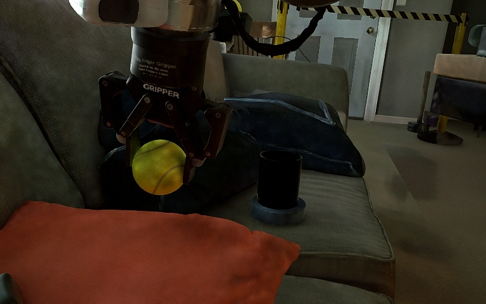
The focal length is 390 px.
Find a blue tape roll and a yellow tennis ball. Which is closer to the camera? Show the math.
Blue tape roll: at (261, 215), depth ≈ 73.6 cm
Yellow tennis ball: at (151, 175), depth ≈ 42.2 cm
Depths: 42.2 < 73.6
Closer: yellow tennis ball
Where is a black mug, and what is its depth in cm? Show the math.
Location: (285, 175)
Edge pixels: (258, 178), (299, 181)
Size in the image = √((299 - 258)² + (181 - 178)²) = 41 px
True size ≈ 8.0 cm
Distance = focal length · true size / size in the image = 390 · 8.0 / 41 = 76.1 cm
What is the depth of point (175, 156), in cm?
43.3
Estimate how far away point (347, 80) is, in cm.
164.4
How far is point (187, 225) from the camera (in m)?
0.443
